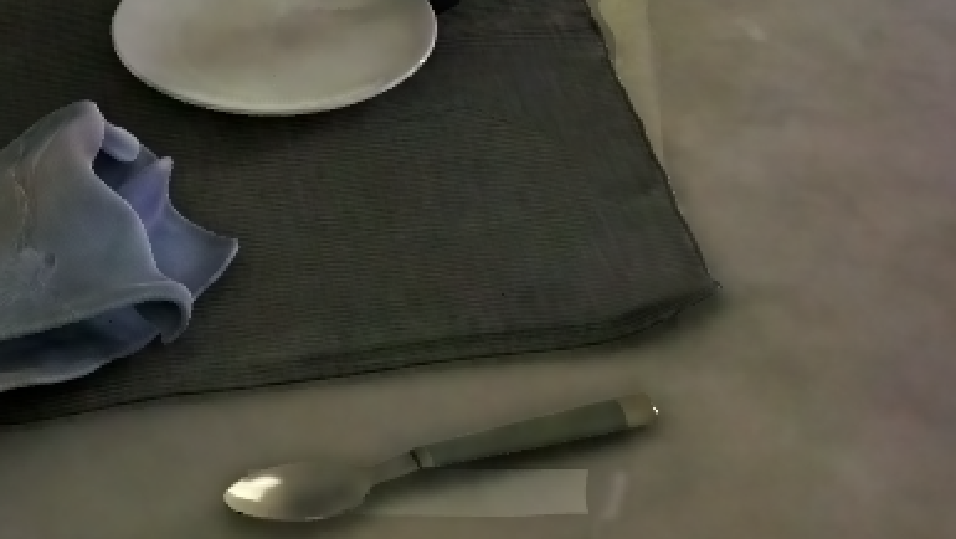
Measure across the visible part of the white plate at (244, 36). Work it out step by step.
True size ≈ 14.0 cm
Opposite edges: (111, 31), (437, 31)
Size in pixels = 437 - 111 = 326 px
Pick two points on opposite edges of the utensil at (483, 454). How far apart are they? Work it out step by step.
True size ≈ 15.9 cm
Opposite edges: (228, 507), (655, 420)
Size in pixels = √((655 - 228)² + (507 - 420)²) = 436 px
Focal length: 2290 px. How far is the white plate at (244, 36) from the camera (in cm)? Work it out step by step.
Depth = focal length × true size / size in pixels = 2290 × 14.0 / 326 = 98.3 cm
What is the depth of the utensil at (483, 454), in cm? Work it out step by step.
Depth = focal length × true size / size in pixels = 2290 × 15.9 / 436 = 83.5 cm
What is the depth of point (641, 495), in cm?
80.6
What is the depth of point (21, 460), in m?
0.807
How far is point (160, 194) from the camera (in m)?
0.895
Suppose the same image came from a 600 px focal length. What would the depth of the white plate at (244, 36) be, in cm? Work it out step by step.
Depth = focal length × true size / size in pixels = 600 × 14.0 / 326 = 25.8 cm
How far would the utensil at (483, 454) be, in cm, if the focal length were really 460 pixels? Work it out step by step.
Depth = focal length × true size / size in pixels = 460 × 15.9 / 436 = 16.8 cm
